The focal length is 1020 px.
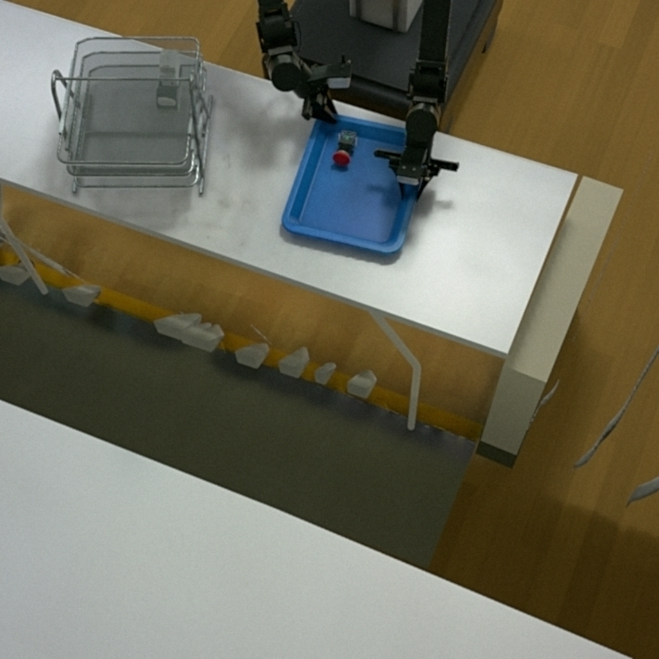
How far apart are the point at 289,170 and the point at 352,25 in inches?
34.58

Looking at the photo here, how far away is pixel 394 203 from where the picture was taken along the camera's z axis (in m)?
2.115

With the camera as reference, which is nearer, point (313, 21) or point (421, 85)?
point (421, 85)

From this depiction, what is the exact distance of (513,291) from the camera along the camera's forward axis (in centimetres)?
202.2

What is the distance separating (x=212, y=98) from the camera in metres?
2.237

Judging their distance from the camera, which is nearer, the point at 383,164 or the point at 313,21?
the point at 383,164

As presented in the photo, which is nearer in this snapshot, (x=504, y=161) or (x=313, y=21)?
(x=504, y=161)

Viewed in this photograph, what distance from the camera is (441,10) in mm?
1894

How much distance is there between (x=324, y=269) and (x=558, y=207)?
50.0cm

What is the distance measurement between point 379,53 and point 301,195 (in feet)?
2.850

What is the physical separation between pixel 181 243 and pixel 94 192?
0.226m

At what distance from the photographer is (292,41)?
205.5cm

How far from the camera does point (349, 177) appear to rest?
2146mm

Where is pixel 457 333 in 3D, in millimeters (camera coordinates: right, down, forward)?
(248, 8, 1987)

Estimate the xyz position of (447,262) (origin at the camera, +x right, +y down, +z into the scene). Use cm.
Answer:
(23.7, -13.4, 205.4)

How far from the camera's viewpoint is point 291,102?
2.237 m

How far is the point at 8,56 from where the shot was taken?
7.608ft

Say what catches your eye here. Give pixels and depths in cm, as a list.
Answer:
- silver mesh rack [149, 145]: 203.3 cm
